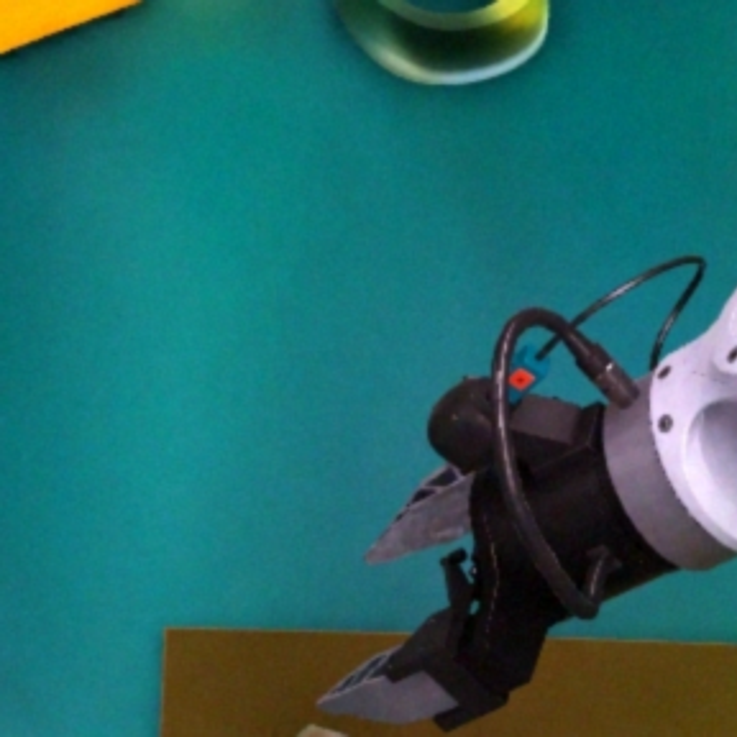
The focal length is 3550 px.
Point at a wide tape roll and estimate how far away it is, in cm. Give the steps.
Pixel: (436, 44)
Opposite edges: (356, 42), (541, 42)
Size in the image = 541 - 356 = 185 px
Real size ≈ 9.8 cm
Distance = focal length * real size / size in the image = 3550 * 9.8 / 185 = 188.1 cm
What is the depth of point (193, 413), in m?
1.708
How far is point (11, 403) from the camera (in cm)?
170.0
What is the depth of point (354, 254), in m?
1.787
